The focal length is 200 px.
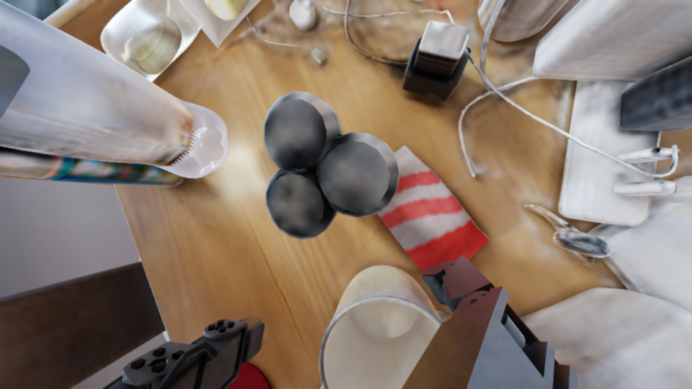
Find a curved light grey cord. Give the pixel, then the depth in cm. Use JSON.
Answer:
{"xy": [488, 31], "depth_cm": 14.6}

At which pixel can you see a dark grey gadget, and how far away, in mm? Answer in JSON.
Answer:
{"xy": [363, 173], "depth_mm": 65}

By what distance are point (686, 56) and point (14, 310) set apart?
665mm

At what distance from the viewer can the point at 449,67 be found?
0.160 m

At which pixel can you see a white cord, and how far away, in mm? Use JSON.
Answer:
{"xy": [675, 151], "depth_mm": 127}

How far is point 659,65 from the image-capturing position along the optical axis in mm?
135

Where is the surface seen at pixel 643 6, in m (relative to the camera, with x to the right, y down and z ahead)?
(0.153, -0.097, 0.104)

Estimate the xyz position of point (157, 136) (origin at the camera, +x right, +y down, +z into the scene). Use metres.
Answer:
(-0.122, -0.038, 0.131)

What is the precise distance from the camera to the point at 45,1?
34.1cm

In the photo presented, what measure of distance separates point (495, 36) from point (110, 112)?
29.6cm

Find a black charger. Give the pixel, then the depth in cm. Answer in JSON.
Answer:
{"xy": [442, 61], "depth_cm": 15.8}

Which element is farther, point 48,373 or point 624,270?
point 48,373

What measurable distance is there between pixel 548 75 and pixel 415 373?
0.229 metres

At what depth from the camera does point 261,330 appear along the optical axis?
146mm

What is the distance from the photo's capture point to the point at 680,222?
0.147 meters

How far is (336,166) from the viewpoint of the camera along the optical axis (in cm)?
6.7

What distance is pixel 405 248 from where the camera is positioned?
7.79 inches

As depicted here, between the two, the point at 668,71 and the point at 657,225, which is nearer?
the point at 668,71

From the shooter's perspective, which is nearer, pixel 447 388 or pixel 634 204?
pixel 447 388

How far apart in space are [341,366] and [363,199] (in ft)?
0.501

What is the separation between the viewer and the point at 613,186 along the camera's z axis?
0.153m
